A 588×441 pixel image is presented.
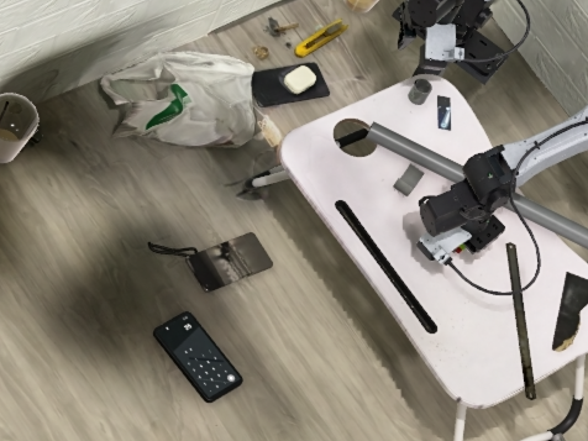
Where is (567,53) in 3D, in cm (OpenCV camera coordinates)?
(52.2, -31.8, 477.7)

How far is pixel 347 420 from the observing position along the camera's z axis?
4.340 meters

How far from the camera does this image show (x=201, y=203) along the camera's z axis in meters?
4.494

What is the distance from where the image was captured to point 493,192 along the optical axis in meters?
4.018

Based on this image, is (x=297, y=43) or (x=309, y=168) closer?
(x=309, y=168)

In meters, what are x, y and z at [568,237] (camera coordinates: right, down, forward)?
(0.476, 0.030, 4.346)

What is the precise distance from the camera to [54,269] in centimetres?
432.8

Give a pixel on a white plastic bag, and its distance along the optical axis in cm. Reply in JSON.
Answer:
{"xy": [224, 109], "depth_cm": 453.0}

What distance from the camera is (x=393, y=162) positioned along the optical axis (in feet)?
14.248

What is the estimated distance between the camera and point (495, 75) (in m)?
4.857

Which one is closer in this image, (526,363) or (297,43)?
(526,363)

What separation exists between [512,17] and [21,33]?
43.33 inches

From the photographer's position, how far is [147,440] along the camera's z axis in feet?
13.791

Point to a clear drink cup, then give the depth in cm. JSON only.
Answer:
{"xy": [10, 132], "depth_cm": 430.8}

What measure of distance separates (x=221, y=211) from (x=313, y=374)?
352 millimetres

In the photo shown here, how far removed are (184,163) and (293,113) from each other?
0.258 metres

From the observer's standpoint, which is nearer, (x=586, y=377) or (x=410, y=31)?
(x=410, y=31)

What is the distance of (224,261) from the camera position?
4.430 meters

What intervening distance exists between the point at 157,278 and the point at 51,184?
255 mm
